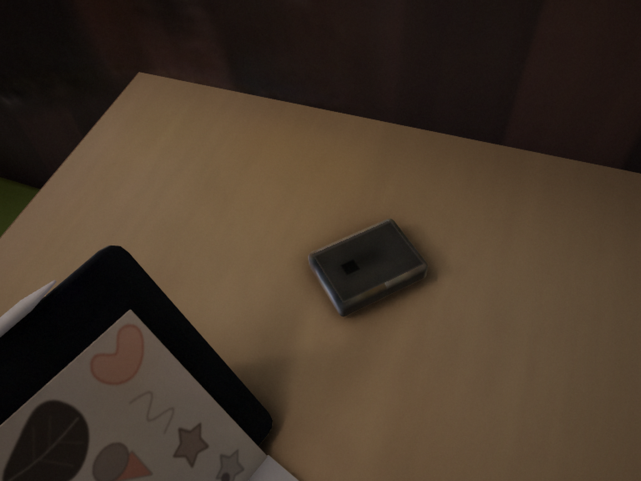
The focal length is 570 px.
How much distance separates the camera from the small dark grey box at pixel 349,276? Use a full sentence.
=> The small dark grey box at pixel 349,276 appears at a camera distance of 47.9 centimeters.
How far from the camera would you say the black rectangular slab at pixel 43,340 is? Use a full sentence.
=> Judging by eye, the black rectangular slab at pixel 43,340 is 32.8 centimeters from the camera.
Judging from the image, how far is the small dark grey box at pixel 349,276 from the black rectangular slab at pixel 43,340? Use a full sentence.
=> A string stretched from the small dark grey box at pixel 349,276 to the black rectangular slab at pixel 43,340 would measure 23.9 centimeters.
For this image, determine the depth of the white stylus at pixel 12,316. Use a full sentence.
=> The distance from the camera to the white stylus at pixel 12,316 comes out to 31.5 centimeters.
camera distance: the point at 93,230 less than the point at 277,472? Return a boolean.
=> false
